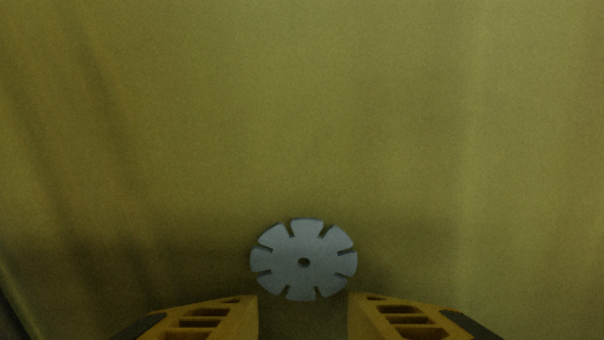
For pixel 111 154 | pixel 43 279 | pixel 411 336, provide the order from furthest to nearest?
1. pixel 43 279
2. pixel 111 154
3. pixel 411 336

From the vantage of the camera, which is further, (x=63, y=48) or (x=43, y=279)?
(x=43, y=279)

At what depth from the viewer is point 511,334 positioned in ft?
0.565

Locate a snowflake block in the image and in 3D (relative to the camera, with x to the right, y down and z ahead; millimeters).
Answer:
[307,228], at (2, 17, 145)

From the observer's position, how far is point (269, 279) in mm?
155

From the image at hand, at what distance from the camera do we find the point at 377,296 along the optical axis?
0.148 meters

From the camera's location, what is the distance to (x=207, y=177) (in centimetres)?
13.8

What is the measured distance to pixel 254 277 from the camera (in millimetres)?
158

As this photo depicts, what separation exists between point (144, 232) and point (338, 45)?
0.080 meters

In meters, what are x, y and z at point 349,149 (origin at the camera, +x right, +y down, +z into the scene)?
(0.013, -0.005, 0.134)

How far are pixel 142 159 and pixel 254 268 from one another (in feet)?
0.157

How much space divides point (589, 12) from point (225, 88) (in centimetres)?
8.8

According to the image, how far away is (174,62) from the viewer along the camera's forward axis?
0.121 m

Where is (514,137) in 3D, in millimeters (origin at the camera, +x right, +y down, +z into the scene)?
(57, -9, 132)

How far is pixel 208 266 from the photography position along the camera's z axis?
0.510 feet

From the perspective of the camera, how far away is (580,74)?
0.402ft

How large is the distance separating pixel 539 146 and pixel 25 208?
146mm
